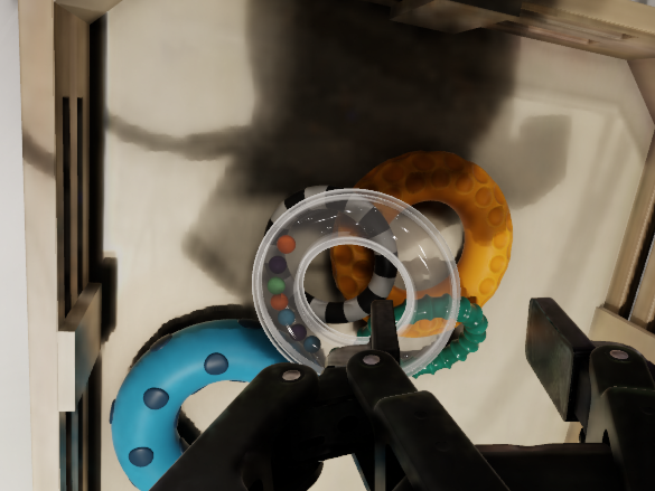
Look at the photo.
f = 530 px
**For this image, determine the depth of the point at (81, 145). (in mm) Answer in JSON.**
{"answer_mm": 203}

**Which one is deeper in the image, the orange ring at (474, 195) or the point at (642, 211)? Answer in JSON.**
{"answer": "point at (642, 211)"}

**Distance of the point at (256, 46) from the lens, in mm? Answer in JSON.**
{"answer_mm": 217}

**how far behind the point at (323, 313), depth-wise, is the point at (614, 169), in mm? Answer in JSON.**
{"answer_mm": 39}

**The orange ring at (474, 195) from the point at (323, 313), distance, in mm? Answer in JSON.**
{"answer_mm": 84}

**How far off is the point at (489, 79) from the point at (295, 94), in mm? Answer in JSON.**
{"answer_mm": 90}

